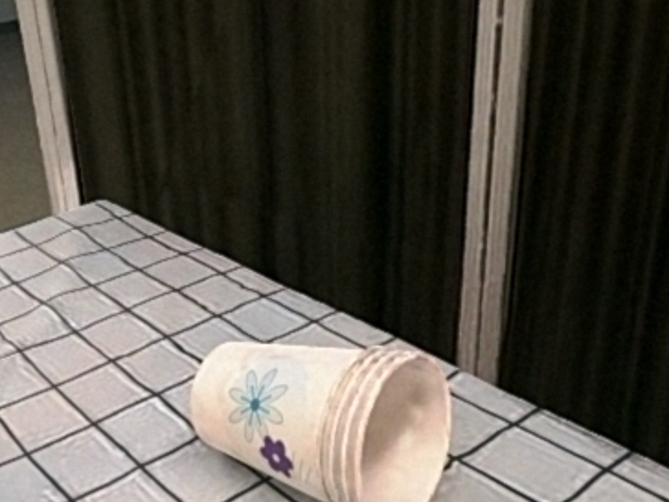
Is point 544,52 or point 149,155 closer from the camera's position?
point 544,52

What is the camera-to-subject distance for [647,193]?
787mm

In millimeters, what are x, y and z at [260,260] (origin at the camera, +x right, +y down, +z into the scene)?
(-86, 10, 984)

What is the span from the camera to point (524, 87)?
33.33 inches

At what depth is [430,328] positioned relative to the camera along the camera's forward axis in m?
0.981

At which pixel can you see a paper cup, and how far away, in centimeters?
(408, 405), 39.3 centimeters

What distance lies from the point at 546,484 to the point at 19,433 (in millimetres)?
254

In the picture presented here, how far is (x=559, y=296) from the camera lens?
89.0 centimetres

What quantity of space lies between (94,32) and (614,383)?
629 mm

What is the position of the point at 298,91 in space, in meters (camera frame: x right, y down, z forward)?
(-0.039, -0.162, 0.892)

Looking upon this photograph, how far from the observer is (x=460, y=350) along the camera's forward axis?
0.978 meters

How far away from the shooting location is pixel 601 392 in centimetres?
88.6

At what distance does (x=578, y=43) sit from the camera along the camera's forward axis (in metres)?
0.794

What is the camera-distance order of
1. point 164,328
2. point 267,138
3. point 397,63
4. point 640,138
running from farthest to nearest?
point 267,138 > point 397,63 > point 640,138 > point 164,328

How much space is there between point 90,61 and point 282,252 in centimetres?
29.7

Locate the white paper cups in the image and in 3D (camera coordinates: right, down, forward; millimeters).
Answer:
[245,403], at (-39, 65, 369)

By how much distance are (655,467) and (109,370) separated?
0.277m

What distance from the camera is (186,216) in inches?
38.50

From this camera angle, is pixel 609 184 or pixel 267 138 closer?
pixel 609 184
